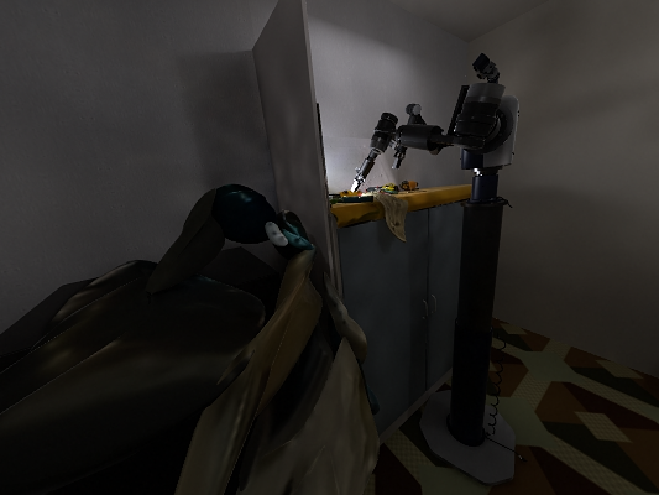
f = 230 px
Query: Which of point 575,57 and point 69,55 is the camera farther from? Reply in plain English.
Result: Point 575,57, by depth.
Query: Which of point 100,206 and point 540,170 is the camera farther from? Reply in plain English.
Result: Point 540,170, by depth.
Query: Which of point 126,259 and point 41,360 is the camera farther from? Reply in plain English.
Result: Point 126,259, by depth.
